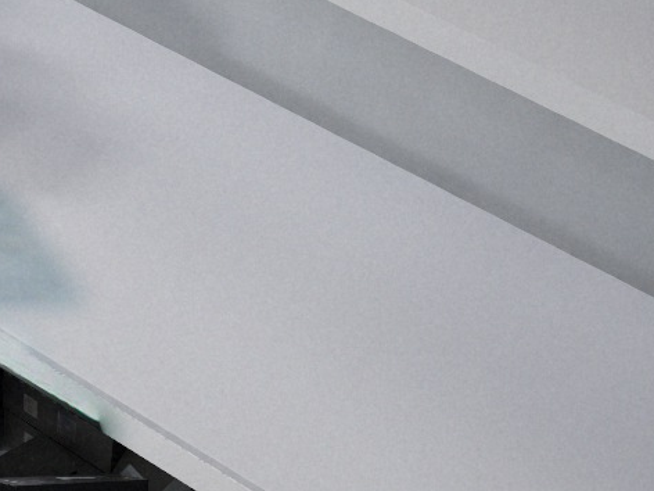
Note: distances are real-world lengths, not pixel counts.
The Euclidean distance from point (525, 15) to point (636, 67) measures 0.1 m.
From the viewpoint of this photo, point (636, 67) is 1.2 m away.
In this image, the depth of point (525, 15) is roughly 1.2 m.
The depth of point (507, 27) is 1.2 m.
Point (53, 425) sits 2.1 m from the camera.
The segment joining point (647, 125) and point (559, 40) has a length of 0.1 m.
